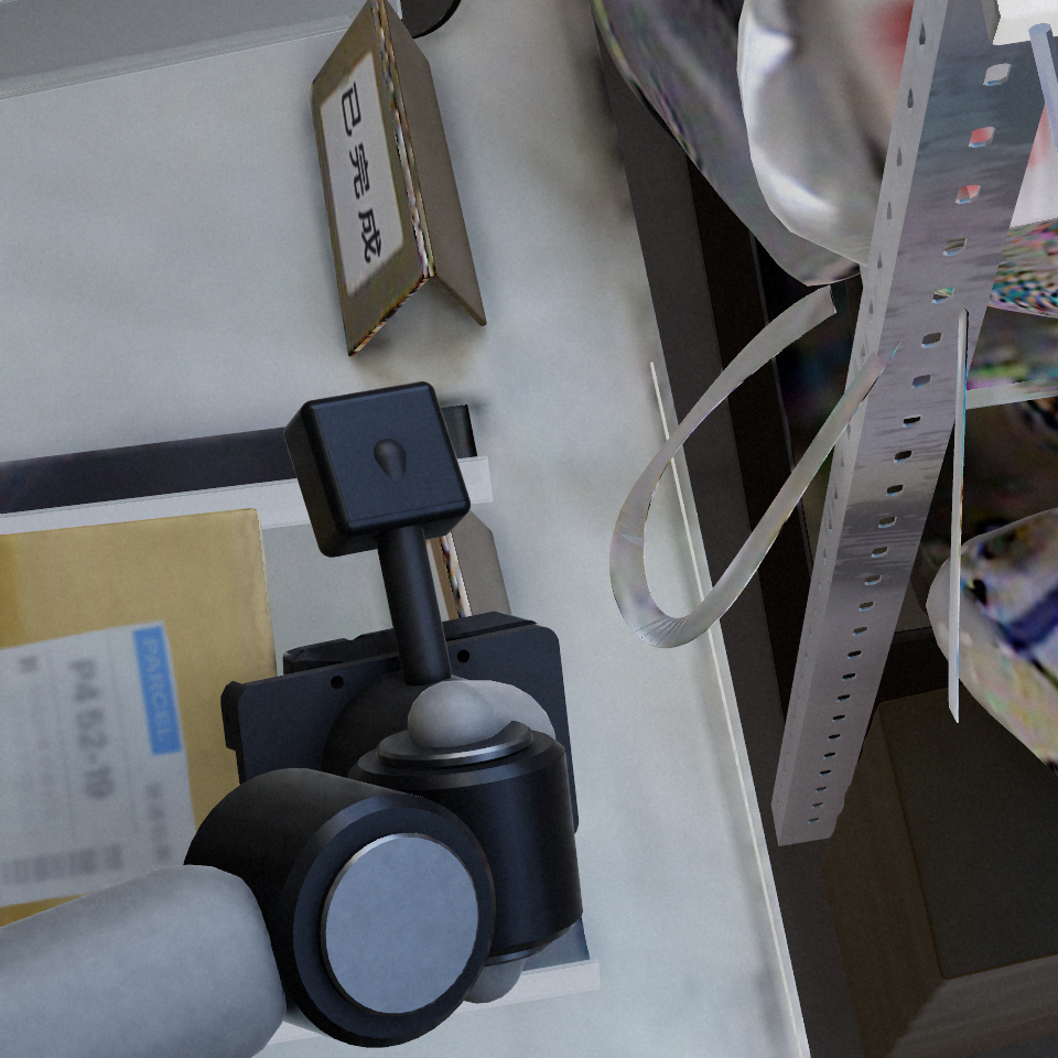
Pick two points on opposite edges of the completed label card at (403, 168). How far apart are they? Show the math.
Physical span ~ 4.8 cm
Edge pixels: (323, 186), (450, 158)
Span in pixels = sqrt((450 - 323)**2 + (186 - 158)**2) = 130 px
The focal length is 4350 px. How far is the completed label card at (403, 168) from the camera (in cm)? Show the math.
Distance = focal length * physical span / span in pixels = 4350 * 4.8 / 130 = 160.6 cm
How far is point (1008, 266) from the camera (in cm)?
130.8
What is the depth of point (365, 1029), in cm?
108.0
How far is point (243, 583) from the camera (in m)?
1.30
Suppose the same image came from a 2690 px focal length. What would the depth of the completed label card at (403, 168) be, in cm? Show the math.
Distance = focal length * physical span / span in pixels = 2690 * 4.8 / 130 = 99.3 cm
